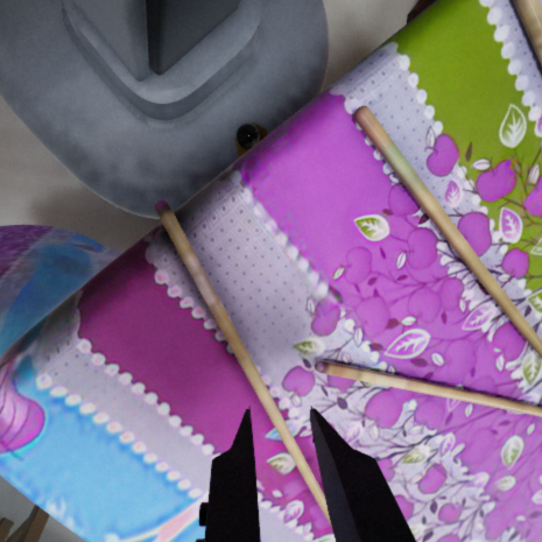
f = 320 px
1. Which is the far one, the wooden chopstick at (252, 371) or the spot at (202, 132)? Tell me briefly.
The spot at (202, 132) is the farther one.
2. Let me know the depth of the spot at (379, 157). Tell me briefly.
About 17.0cm from the camera.
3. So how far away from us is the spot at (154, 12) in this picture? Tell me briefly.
It's roughly 29.7cm from the lens.
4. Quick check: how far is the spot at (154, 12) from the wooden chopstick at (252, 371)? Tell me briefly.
Close to 33.2cm.
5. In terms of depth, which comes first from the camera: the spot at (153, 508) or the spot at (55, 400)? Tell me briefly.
The spot at (55, 400) is nearer.
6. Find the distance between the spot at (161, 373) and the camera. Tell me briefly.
Maybe 15.6cm.
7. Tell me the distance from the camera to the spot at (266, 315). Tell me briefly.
Estimated at 16.7cm.
